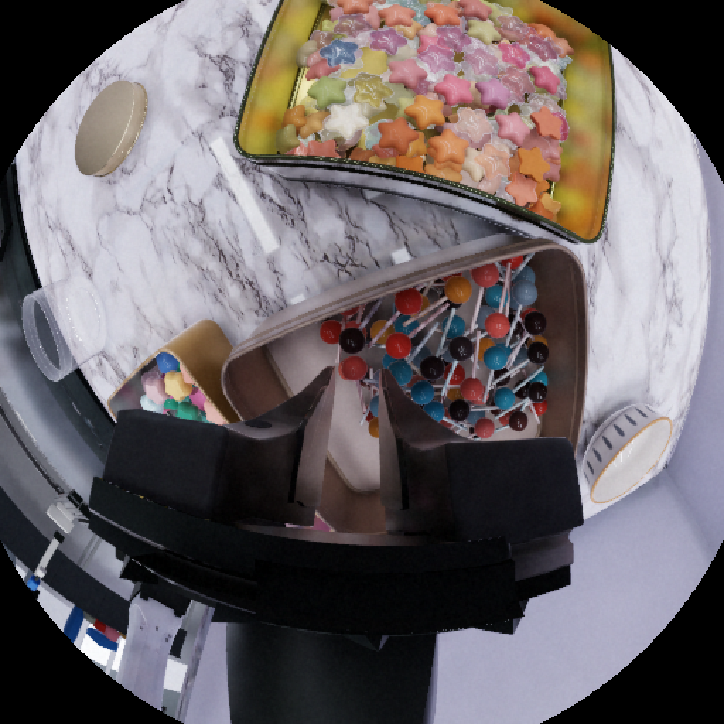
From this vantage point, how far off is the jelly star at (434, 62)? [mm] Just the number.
76

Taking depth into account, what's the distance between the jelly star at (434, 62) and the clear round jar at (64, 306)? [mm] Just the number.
291

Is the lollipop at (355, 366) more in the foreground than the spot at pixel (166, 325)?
Yes

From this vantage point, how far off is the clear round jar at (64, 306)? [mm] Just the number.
123

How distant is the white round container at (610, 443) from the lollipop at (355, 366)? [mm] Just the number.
230

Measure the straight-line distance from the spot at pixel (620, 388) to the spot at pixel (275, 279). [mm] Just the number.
309

